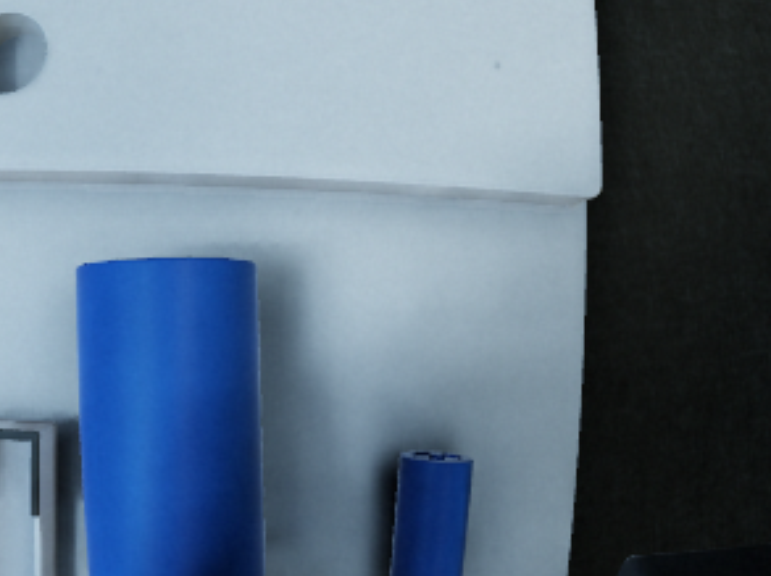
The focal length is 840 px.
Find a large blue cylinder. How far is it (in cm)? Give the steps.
Pixel: (174, 532)
Edges: (79, 433), (260, 428)
Span in the image = √((260 - 79)² + (433 - 428)²) = 181 px
Physical span ≈ 3.1 cm
Depth = focal length × physical span / span in the image = 840 × 3.1 / 181 = 14.4 cm
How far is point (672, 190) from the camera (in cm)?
17.9
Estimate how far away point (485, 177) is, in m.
0.156
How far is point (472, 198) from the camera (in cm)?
16.7
